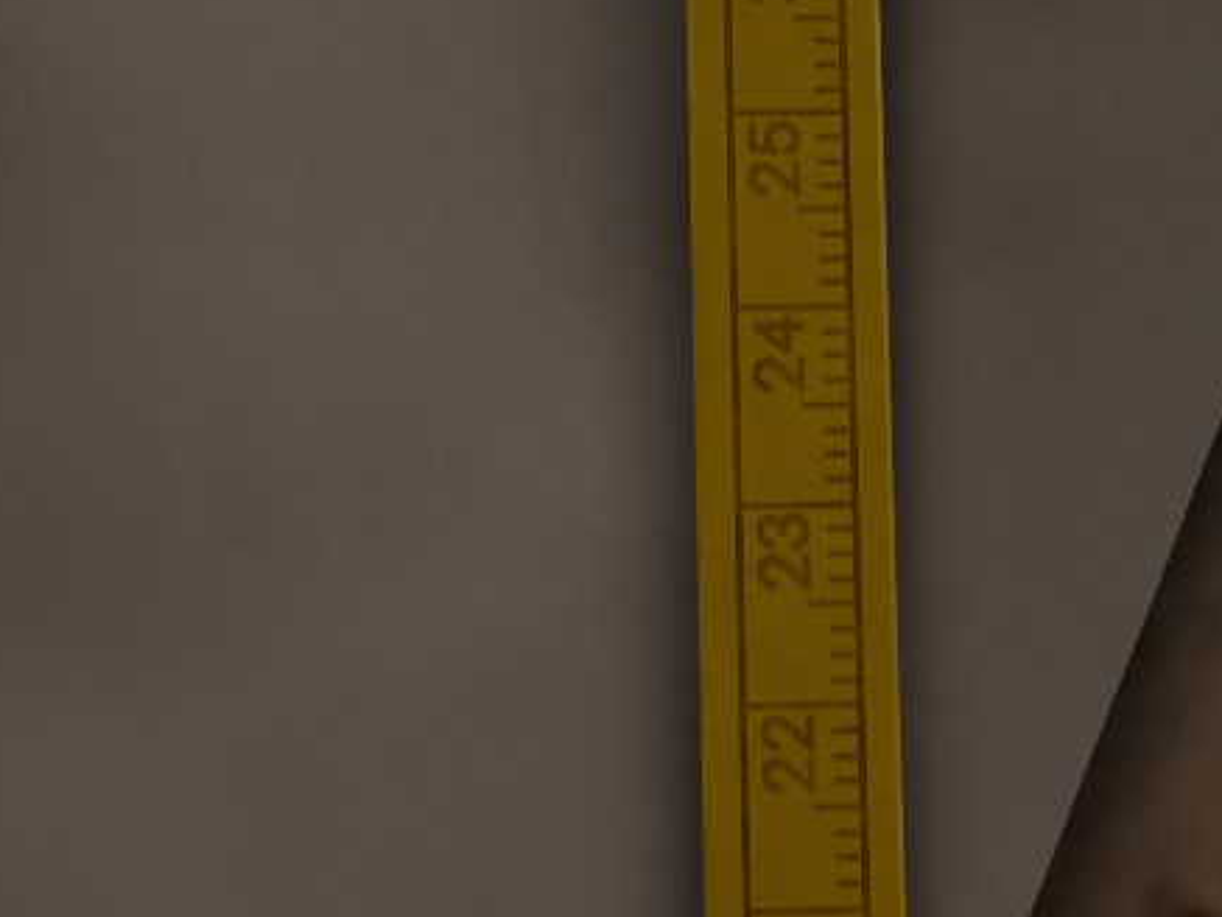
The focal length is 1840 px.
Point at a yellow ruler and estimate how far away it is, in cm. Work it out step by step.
Location: (815, 325)
Edge pixels: (699, 628), (897, 624)
Apparent span = √((897 − 699)² + (628 − 624)²) = 198 px
Physical span ≈ 2.5 cm
Depth = focal length × physical span ÷ apparent span = 1840 × 2.5 ÷ 198 = 23.2 cm
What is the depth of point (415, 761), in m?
0.240
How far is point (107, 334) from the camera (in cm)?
24.1
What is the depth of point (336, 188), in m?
0.251
